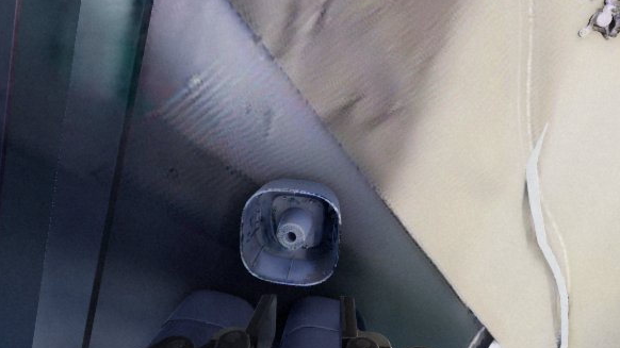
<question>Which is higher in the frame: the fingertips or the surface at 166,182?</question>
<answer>the surface at 166,182</answer>
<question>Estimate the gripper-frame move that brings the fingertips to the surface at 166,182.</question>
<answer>145 millimeters to the left, 61 millimeters up, 119 millimeters forward</answer>
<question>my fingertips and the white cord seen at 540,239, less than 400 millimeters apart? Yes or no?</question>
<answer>yes</answer>
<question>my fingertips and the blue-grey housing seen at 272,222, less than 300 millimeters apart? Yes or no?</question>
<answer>yes</answer>
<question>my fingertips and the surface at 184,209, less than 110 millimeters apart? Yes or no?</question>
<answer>no</answer>
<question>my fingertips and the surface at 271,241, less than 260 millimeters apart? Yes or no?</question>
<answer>yes</answer>
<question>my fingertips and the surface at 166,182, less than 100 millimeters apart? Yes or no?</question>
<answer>no</answer>
